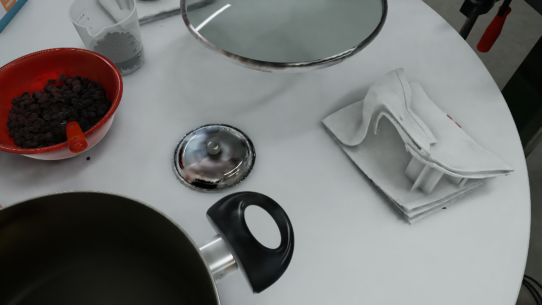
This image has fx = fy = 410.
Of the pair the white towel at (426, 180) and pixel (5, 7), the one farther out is pixel (5, 7).
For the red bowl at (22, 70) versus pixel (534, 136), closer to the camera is the red bowl at (22, 70).
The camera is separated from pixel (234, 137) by 488 mm.
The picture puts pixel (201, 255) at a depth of 305 mm.
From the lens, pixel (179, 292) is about 391 mm away.
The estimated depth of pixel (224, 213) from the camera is 327 mm.
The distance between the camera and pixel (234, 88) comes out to 555 mm.
